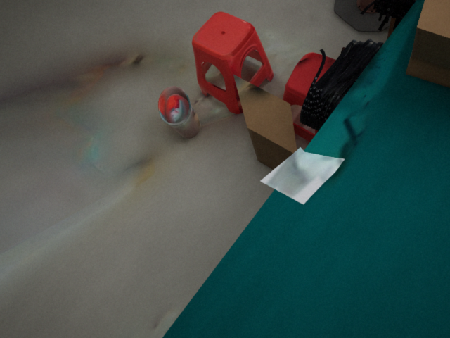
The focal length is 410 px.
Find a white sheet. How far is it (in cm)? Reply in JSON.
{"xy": [304, 174], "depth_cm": 175.0}
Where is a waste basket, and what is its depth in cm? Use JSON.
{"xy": [177, 100], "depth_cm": 266.3}
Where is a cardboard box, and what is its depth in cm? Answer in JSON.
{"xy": [273, 143], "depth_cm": 219.0}
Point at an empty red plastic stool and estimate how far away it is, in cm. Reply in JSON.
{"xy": [214, 42], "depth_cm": 246.1}
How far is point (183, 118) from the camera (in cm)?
261.8
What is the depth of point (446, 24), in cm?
149.4
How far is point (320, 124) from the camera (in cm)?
204.0
